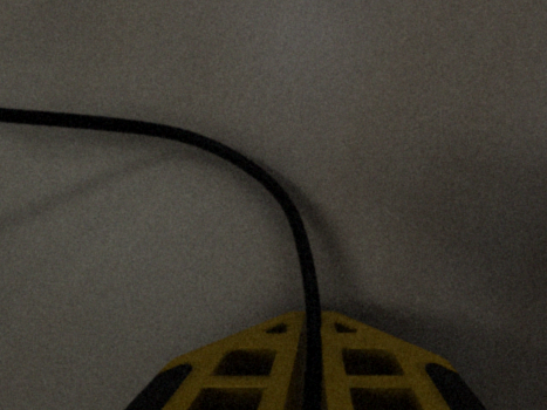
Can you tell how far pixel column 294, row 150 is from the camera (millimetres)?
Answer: 106 mm.
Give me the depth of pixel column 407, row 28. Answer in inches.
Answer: 4.0 in.
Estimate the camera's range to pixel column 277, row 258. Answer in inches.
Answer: 4.1 in.
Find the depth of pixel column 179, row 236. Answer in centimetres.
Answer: 11.1 cm.
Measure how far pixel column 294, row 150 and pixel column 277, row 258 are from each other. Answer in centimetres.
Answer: 3.7 cm.
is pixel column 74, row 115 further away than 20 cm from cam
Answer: No.
